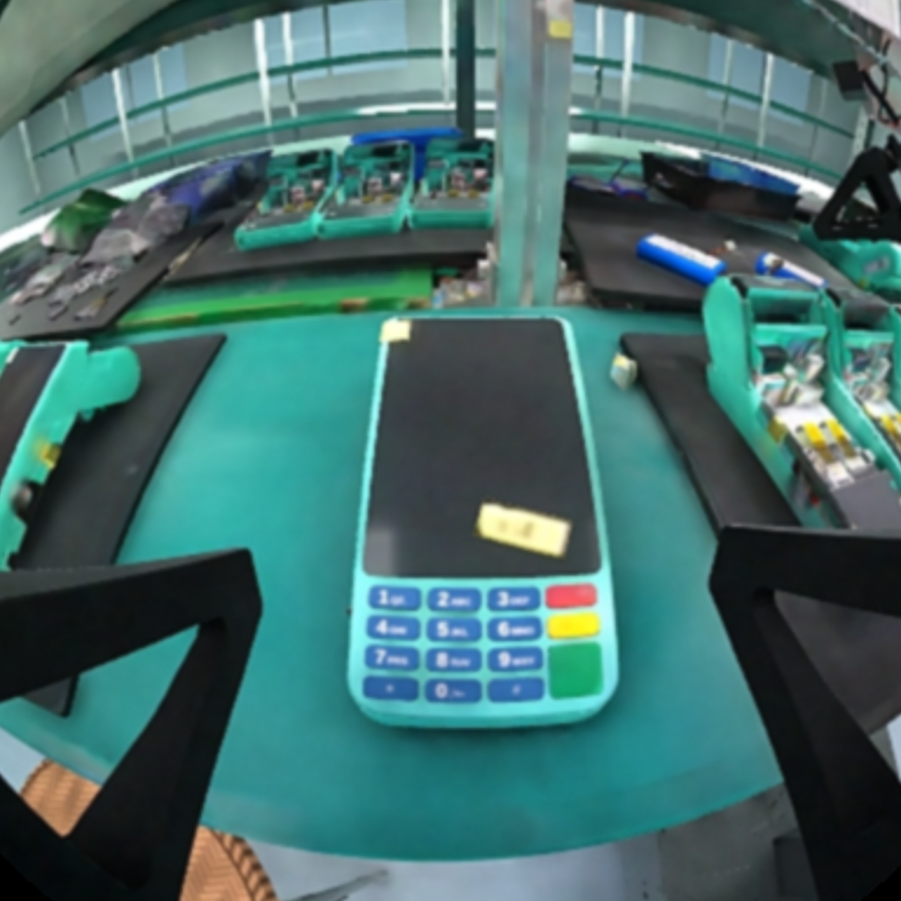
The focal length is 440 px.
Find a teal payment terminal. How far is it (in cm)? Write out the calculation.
Position in the image: (506, 469)
Edges: (358, 521), (605, 521)
Apparent size = 605 − 358 = 247 px
True size ≈ 7.3 cm
Distance = focal length × true size ÷ apparent size = 440 × 7.3 ÷ 247 = 13.0 cm
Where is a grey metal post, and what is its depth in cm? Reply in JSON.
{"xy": [541, 24], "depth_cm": 17.8}
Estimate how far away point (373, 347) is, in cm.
26.0
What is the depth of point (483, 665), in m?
0.100
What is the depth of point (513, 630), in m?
0.105
